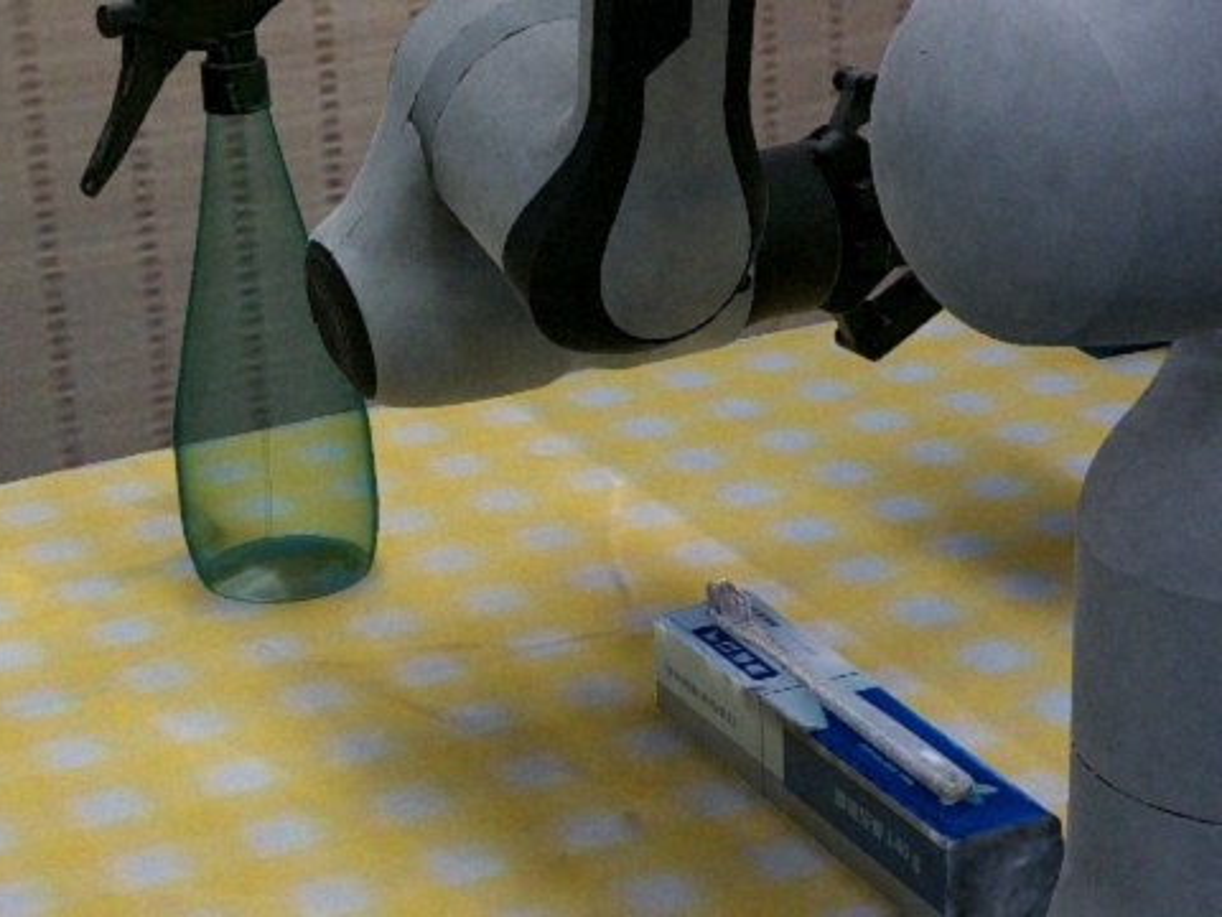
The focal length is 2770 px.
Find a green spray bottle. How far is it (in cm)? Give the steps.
Position in the image: (299, 464)
Edges: (240, 115), (289, 603)
Size in the image = √((289 − 240)² + (603 − 115)²) = 490 px
Real size ≈ 23.1 cm
Distance = focal length × real size ÷ size in the image = 2770 × 23.1 ÷ 490 = 130.6 cm
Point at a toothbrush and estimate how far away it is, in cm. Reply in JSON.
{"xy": [925, 760], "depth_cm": 101.4}
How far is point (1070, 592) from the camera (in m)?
1.27
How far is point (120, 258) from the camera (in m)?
1.81
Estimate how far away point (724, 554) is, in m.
1.33
